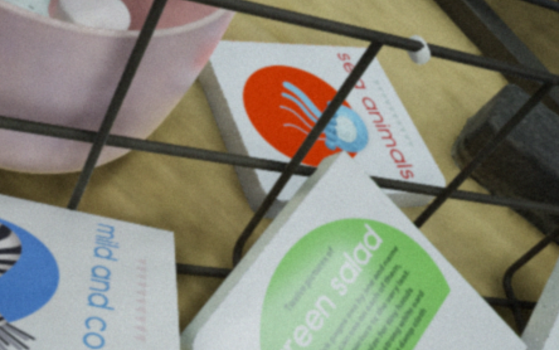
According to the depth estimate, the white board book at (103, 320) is 20 cm from the camera.
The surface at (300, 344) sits 24 cm from the camera.
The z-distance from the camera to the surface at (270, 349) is 23 cm.
